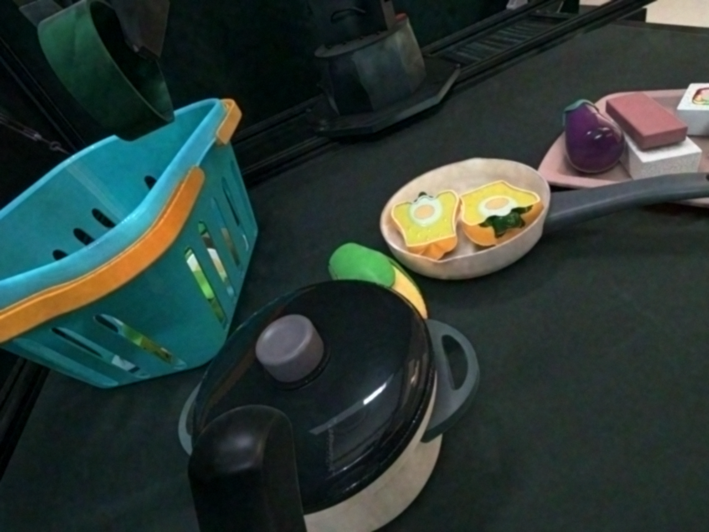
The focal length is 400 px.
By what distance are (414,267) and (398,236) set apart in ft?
0.180

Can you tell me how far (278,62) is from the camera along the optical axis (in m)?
0.677

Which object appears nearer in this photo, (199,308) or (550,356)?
(550,356)

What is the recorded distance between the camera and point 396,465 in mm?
150

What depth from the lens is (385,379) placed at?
15.5 centimetres

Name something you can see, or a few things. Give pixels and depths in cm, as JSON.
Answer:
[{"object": "pink block", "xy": [656, 131], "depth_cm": 26.7}, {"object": "yellow toy food", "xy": [432, 225], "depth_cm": 29.1}, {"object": "purple toy eggplant", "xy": [587, 126], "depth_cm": 29.4}]

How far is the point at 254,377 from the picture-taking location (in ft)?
0.584

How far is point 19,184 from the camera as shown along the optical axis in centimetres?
47.6

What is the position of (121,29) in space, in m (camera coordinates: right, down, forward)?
(-0.092, -0.093, 0.159)

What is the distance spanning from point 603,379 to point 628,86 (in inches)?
13.22

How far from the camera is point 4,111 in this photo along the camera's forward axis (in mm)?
508

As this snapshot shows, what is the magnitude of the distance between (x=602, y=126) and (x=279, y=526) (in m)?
0.328

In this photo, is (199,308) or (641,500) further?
(199,308)

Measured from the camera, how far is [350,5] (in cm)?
47.0

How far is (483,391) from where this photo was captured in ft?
0.704

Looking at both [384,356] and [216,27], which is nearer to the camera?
[384,356]

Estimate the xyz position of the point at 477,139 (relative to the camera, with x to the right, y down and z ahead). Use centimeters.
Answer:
(12.7, -13.1, 41.8)

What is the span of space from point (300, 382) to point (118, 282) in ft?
0.351
